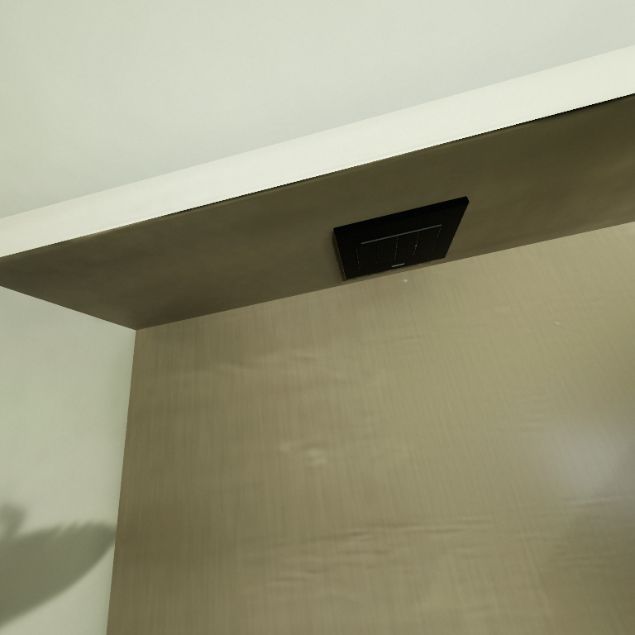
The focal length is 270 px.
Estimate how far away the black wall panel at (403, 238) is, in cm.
26.6
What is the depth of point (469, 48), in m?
0.174
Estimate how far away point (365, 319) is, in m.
0.345
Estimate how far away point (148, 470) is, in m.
0.329
